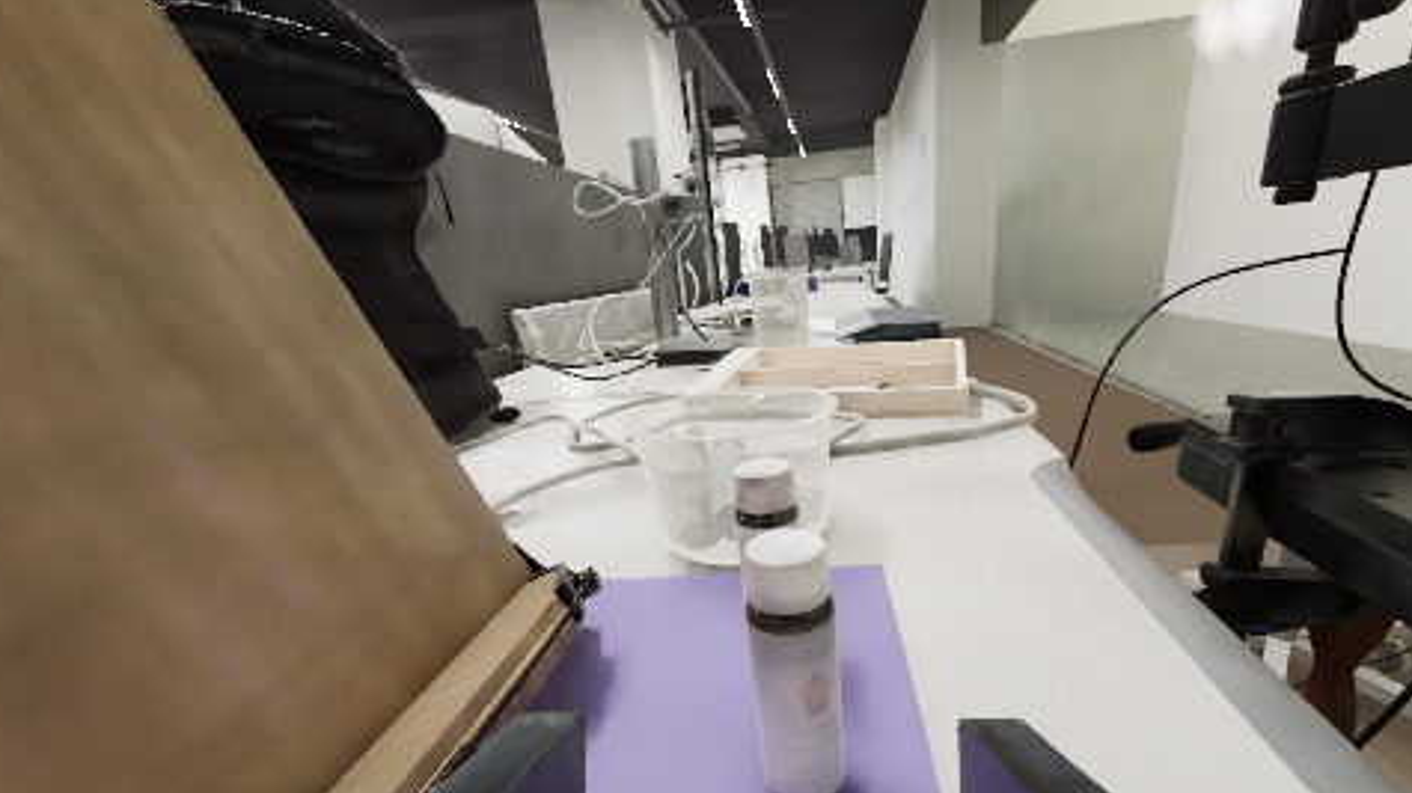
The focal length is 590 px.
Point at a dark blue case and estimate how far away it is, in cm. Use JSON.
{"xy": [887, 325], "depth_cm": 83.1}
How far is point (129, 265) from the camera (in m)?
0.157
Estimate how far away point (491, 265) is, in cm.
106.3
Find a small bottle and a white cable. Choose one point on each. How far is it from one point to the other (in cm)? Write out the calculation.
Small bottle: pixel (804, 770), depth: about 15.8 cm
White cable: pixel (1012, 396), depth: about 55.2 cm
Difference in the image plane: about 27.2 cm
Depth difference = 55.2 - 15.8 = 39.4 cm
Straight-line distance = sqrt(difference in the image plane^2 + depth difference^2) = sqrt(27.2^2 + 39.4^2) = 47.9 cm
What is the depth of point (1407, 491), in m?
0.245
